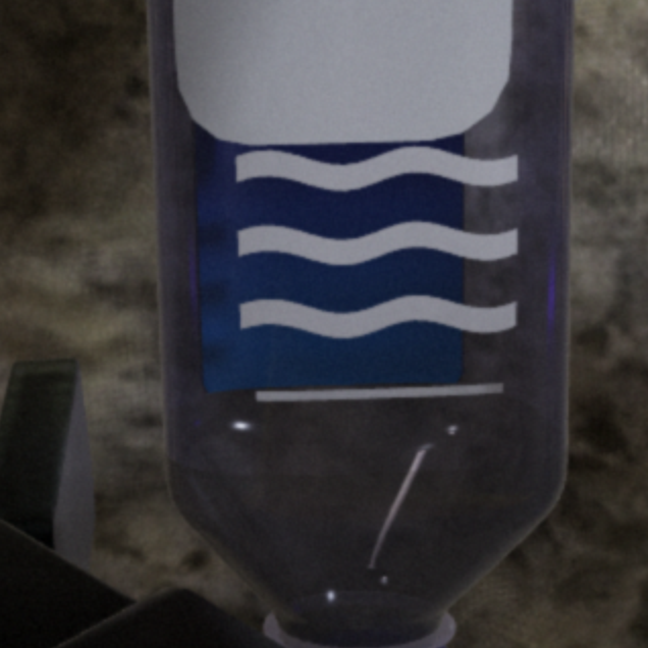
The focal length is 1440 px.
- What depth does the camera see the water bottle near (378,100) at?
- Approximately 0.193 m.
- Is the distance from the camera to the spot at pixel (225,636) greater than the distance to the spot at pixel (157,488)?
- No.
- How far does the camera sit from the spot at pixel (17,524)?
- Approximately 0.122 m.
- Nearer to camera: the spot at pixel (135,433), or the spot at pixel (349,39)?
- The spot at pixel (349,39).
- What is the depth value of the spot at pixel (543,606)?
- Approximately 0.272 m.
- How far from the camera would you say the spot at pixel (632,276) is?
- Approximately 0.265 m.
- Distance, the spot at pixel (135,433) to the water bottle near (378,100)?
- Approximately 0.093 m.
